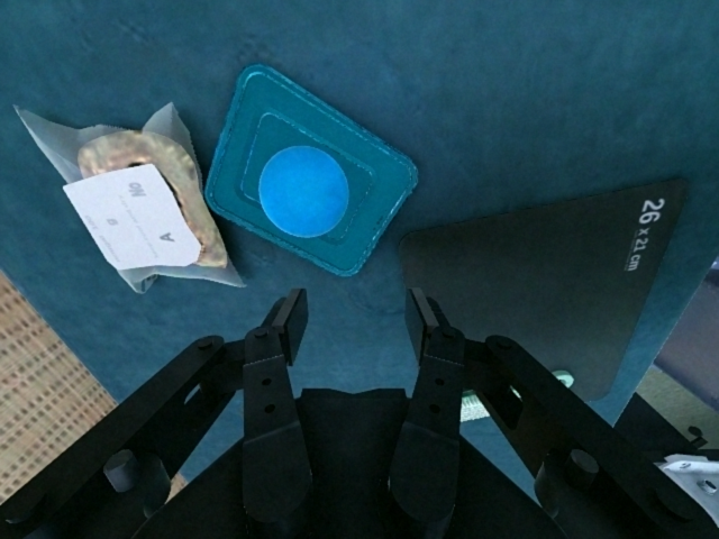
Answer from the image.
the surface at (540, 116) up/down from approach axis (gripper frame) (cm; count up as positive): 10.5
sideways and up-down gripper shift to the blue ball (cm; count left and up as positive): [2.2, 5.7]
finger alignment to the surface at (536, 96) (cm; positive means left and up): [-13.2, 11.8]
fingertips → the surface at (52, 254) (cm): 31.0
forward distance from the jaw tips along the approach axis to the blue ball (cm): 4.3
sideways offset of the surface at (540, 116) from fingertips (cm; positive means left): -13.9
fingertips to the surface at (536, 96) along approach axis (cm): 10.0
